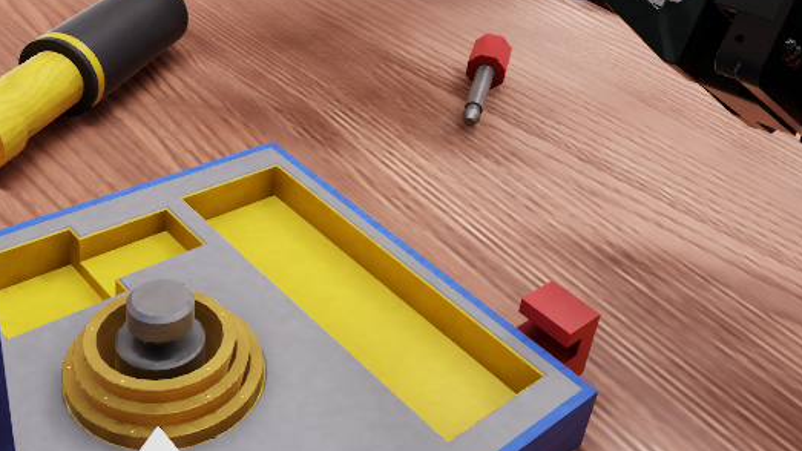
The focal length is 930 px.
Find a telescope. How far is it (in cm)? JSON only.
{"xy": [82, 72], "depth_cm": 43.1}
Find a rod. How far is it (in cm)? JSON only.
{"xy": [488, 54], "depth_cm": 52.8}
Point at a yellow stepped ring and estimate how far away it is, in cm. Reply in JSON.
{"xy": [98, 395], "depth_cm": 25.9}
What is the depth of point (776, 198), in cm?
48.2
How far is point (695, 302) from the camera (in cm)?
39.7
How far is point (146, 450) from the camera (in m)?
0.217
